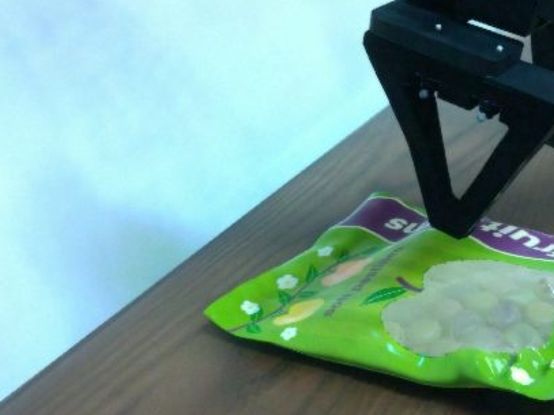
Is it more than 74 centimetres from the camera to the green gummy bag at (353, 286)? No.
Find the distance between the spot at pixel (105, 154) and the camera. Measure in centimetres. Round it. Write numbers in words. Fifty-two centimetres.
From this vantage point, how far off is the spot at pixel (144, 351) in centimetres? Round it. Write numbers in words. Thirty-nine centimetres.
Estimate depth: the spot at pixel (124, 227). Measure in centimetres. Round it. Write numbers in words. Fifty-three centimetres.
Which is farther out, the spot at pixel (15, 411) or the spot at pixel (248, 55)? The spot at pixel (248, 55).
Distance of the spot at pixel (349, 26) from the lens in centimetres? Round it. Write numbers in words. Eighty centimetres.
